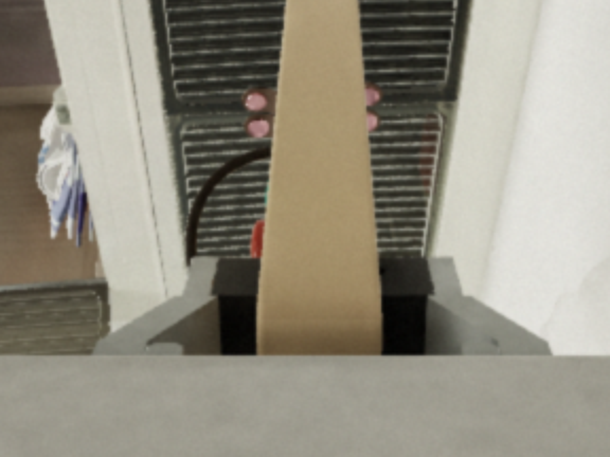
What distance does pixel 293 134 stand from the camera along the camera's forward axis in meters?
0.203

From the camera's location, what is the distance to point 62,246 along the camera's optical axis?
0.898 m

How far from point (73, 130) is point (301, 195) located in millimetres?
534

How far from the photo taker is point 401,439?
0.120 metres

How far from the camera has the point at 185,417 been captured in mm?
125

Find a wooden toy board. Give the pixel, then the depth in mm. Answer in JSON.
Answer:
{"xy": [318, 267], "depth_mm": 164}

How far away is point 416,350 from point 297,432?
2.24 inches

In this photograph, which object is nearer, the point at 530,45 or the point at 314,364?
the point at 314,364

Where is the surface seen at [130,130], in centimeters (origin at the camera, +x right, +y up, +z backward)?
(-12.0, 6.8, -67.6)

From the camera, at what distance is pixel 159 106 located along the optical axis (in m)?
0.662

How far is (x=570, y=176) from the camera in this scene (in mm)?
591

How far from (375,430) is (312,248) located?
5.2 cm

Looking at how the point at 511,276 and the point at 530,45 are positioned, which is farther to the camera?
the point at 511,276

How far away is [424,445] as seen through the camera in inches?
4.70

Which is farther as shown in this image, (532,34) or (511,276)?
(511,276)

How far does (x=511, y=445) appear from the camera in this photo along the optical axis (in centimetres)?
11.9

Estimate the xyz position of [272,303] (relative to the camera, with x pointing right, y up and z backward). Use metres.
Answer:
(-0.005, -0.012, -0.158)
